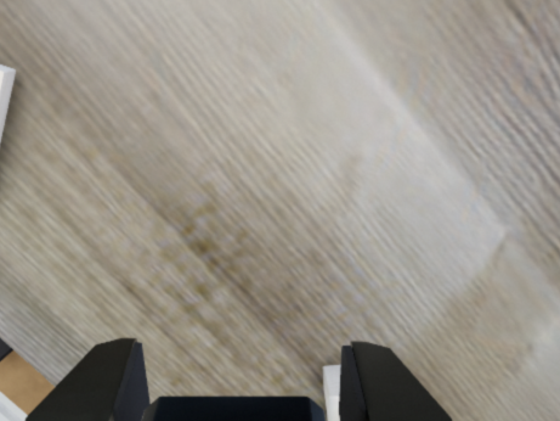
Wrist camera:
Question: So how far away from us is the point at column 332, row 66 in this picture? A rough figure will do.
Answer: 29 cm

Question: i need the depth for the point at column 231, row 155
A rough figure will do.
Answer: 30 cm

Question: In this image, which is closer: the point at column 362, row 408 or the point at column 194, row 86?
Answer: The point at column 362, row 408

